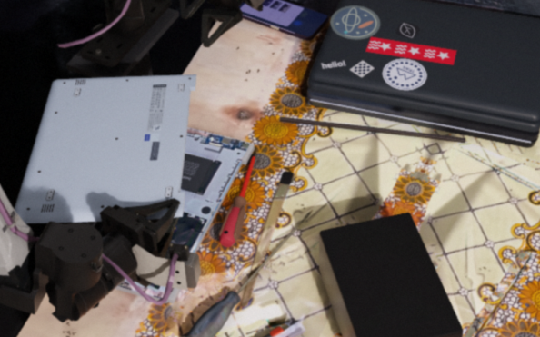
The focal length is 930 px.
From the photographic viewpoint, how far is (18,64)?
223.1 cm

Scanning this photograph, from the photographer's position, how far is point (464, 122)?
4.788 ft

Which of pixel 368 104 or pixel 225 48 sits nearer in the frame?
pixel 368 104

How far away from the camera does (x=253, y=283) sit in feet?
4.245

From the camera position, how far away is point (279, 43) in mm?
1658

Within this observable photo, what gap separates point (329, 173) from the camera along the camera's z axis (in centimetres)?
143.5

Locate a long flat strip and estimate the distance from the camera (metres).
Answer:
(276,199), 1.399 metres

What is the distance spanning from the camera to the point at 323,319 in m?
1.253

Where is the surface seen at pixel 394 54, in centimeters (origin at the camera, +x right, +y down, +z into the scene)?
(20.5, -18.8, 152.6)

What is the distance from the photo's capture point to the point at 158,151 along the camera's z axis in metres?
1.307

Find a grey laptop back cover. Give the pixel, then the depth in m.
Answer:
(120, 127), 1.351 m

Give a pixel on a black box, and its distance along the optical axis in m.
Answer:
(383, 287), 1.181 m

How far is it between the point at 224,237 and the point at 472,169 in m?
0.405

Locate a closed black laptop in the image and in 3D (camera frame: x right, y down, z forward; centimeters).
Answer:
(465,60), at (32.1, -17.7, 151.1)

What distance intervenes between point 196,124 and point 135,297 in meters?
0.347

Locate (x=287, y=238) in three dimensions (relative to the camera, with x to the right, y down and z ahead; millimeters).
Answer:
(26, 101, 1343)

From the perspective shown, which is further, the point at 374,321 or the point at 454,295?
the point at 454,295

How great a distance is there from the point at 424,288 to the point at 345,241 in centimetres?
12.5

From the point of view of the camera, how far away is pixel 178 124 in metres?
1.350

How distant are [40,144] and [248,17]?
52.7cm

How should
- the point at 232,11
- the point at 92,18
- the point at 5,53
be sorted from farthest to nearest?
the point at 5,53
the point at 92,18
the point at 232,11
